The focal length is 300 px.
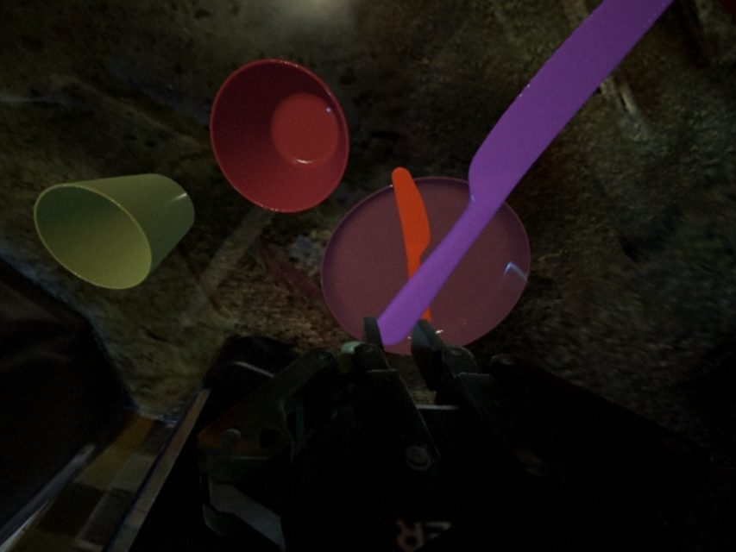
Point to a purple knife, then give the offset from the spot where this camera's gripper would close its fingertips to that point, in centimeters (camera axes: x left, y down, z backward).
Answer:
(611, 33), offset (-5.6, -10.2, 8.0)

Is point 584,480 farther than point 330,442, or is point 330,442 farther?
point 330,442

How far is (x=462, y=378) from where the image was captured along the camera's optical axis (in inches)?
4.01

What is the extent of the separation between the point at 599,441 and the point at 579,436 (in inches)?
0.69

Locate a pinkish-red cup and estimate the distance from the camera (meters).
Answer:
(280, 120), 0.227 meters

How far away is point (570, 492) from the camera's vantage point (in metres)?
0.071

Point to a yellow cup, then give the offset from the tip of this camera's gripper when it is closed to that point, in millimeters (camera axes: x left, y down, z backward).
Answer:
(81,227), offset (232, -70, -36)

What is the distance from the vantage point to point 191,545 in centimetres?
29.6

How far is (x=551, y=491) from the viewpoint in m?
0.065

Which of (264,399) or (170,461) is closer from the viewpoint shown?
(264,399)

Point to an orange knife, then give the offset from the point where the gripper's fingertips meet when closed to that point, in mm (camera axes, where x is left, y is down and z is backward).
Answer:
[411, 196], offset (-19, -95, -64)

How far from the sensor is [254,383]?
33.4cm

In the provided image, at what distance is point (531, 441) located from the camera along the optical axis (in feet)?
0.254

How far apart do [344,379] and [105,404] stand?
423mm

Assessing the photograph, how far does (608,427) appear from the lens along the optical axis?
0.091 meters

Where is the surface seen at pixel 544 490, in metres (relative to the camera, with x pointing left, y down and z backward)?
(-0.036, 0.045, -0.065)

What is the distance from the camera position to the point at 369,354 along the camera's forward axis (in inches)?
4.65

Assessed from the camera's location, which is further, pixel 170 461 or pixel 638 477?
pixel 170 461

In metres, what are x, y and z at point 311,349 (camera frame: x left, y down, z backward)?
(0.024, 0.031, -0.119)

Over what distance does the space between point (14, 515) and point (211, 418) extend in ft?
0.626
